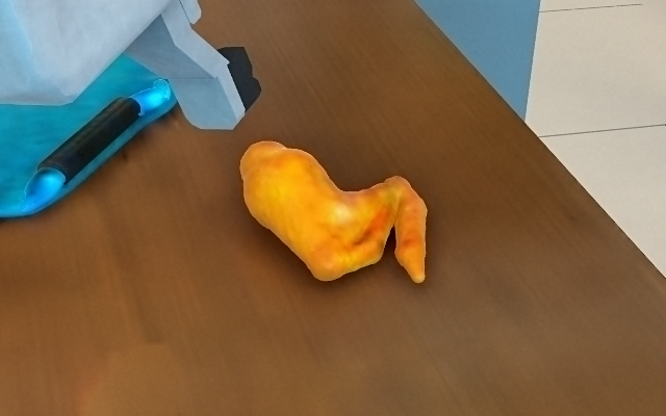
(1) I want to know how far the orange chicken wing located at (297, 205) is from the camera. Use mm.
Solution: 346
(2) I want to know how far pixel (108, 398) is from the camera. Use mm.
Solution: 300
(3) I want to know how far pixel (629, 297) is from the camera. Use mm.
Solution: 342
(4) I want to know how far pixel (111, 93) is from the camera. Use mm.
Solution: 440
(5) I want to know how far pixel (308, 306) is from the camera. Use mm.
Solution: 335
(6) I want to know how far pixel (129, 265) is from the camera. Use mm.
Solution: 350
